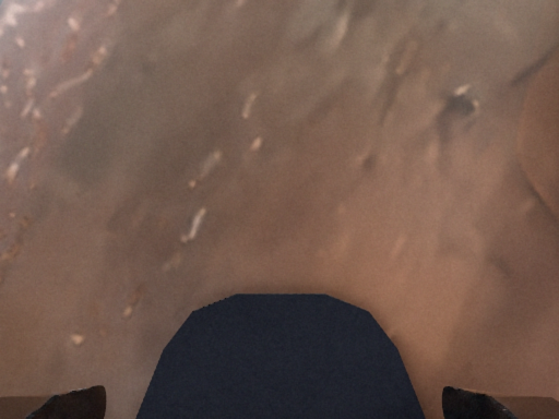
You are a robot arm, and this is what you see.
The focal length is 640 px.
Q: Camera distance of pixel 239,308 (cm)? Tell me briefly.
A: Estimated at 17.3 cm.
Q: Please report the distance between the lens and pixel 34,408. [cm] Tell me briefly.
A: Close to 11.7 cm.
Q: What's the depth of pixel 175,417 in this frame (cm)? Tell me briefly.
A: Pixel 175,417 sits about 17.3 cm away.
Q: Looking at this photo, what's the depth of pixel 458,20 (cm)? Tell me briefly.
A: The depth is 17.8 cm.
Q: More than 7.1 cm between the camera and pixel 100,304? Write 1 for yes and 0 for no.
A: 1
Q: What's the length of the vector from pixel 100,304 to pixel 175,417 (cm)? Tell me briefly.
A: approx 3.7 cm
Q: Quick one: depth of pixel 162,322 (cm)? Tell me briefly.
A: Roughly 17.7 cm.
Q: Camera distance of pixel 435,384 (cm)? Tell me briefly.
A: The camera is 17.7 cm from pixel 435,384.
